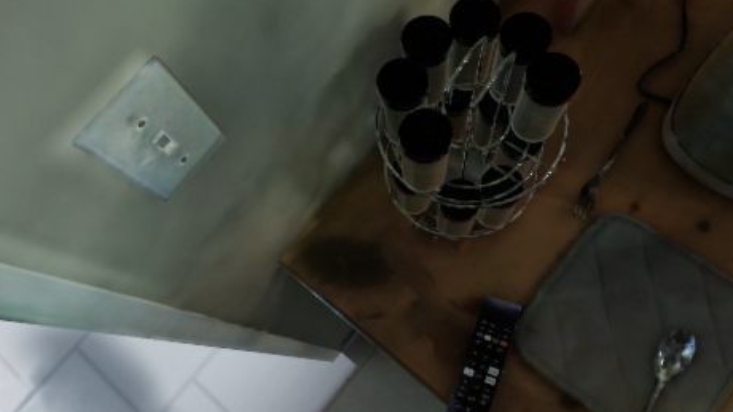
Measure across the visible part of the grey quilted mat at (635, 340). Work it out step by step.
Actual size ≈ 21.2 cm
Edge pixels: (588, 410), (694, 254)
Apparent size = √((694 − 588)² + (410 − 254)²) = 189 px
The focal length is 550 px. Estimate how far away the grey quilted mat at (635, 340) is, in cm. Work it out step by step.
Depth = focal length × actual size ÷ apparent size = 550 × 21.2 ÷ 189 = 61.7 cm
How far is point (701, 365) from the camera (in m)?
0.587
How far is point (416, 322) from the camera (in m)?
0.646
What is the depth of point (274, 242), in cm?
64.0
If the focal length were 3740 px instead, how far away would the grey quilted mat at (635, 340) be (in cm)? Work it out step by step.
Depth = focal length × actual size ÷ apparent size = 3740 × 21.2 ÷ 189 = 419.5 cm
